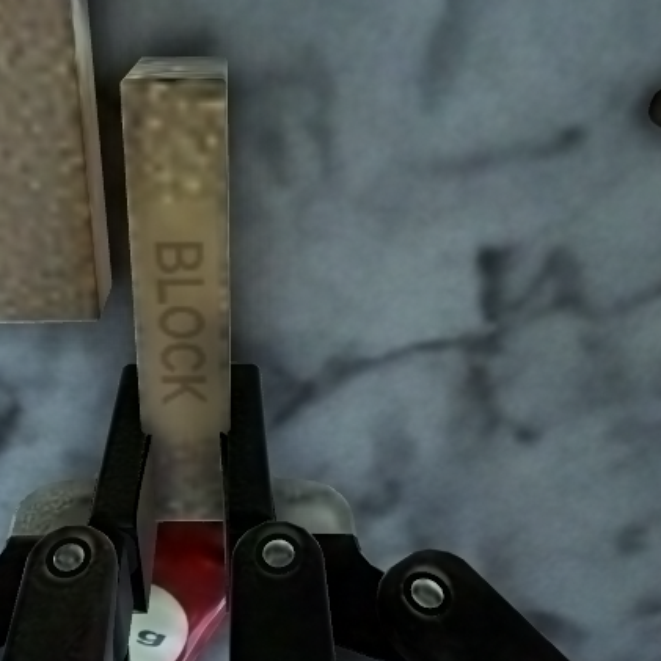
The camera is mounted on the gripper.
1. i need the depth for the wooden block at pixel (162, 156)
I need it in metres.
0.099 metres
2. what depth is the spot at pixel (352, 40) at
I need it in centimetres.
11.8 centimetres
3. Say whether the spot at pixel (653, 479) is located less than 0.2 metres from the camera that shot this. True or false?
true
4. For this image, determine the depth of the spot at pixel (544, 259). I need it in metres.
0.142 metres
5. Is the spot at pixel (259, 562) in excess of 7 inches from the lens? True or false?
false
